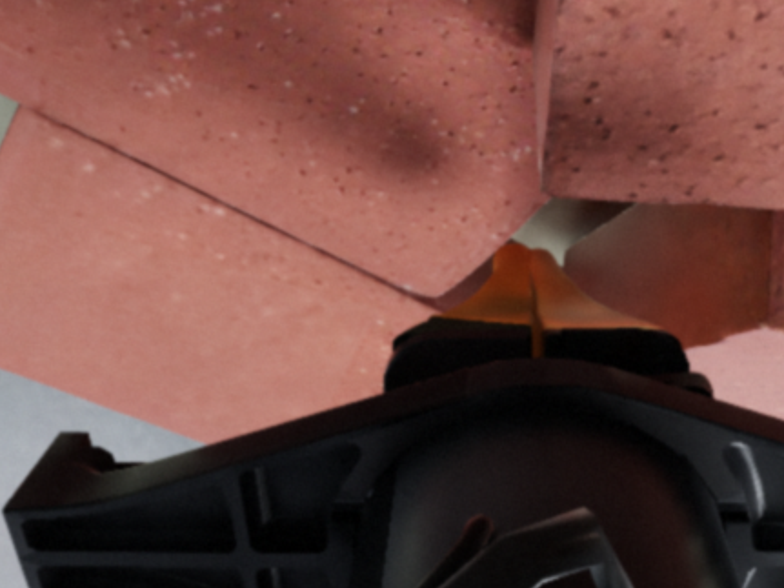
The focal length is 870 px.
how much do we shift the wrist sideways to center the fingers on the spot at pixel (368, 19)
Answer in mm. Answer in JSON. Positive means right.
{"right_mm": -37}
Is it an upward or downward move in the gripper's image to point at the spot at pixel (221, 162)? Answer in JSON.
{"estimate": "up"}
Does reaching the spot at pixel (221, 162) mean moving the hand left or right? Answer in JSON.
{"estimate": "left"}
